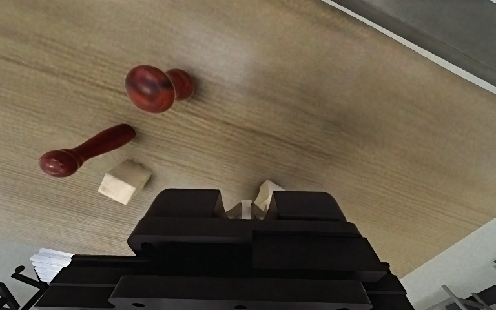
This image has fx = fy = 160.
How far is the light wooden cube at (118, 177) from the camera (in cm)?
15.6
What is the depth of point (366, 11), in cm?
12.3
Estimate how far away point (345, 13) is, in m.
0.116
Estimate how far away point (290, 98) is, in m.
0.144
